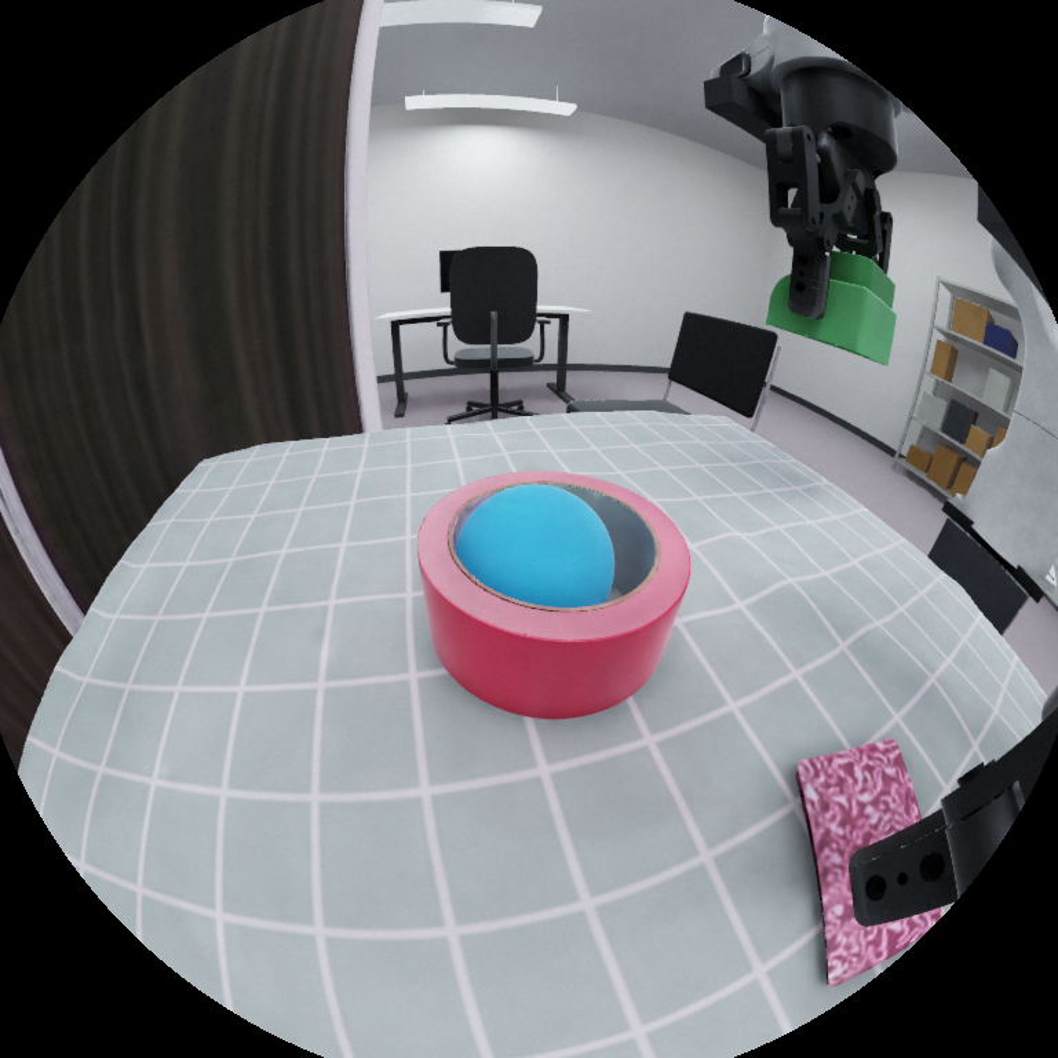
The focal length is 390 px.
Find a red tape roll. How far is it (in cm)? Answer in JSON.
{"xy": [499, 659], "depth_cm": 11.0}
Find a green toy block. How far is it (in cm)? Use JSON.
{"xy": [867, 332], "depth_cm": 13.1}
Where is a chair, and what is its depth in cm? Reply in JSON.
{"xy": [699, 356], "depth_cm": 116.7}
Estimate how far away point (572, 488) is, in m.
0.173
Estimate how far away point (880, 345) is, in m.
0.142
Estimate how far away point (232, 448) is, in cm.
33.1
